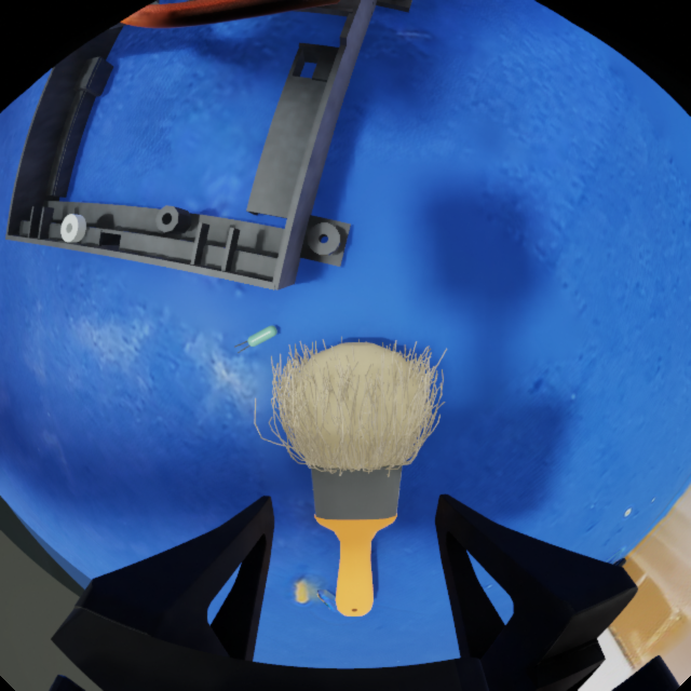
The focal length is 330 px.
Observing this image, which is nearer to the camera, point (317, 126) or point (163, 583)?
point (163, 583)

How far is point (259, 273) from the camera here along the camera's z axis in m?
0.090

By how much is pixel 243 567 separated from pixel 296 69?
0.559 feet

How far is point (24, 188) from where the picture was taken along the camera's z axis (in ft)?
0.257

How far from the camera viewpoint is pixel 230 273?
0.272 feet

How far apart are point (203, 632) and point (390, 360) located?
0.301ft

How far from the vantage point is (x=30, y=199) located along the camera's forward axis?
0.084 m

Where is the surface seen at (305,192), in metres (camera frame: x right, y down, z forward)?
(-0.011, -0.042, 0.084)

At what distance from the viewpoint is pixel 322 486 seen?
0.383 ft

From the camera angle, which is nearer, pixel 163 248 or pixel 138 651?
pixel 138 651

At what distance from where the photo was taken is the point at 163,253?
88 mm

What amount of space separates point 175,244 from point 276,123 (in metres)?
0.051

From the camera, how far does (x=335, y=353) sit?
4.13 inches

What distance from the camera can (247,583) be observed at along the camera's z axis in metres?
0.083

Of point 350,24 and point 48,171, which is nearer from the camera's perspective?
point 350,24

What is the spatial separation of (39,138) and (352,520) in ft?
0.690

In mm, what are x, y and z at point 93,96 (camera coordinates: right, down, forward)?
(-116, -114, 88)
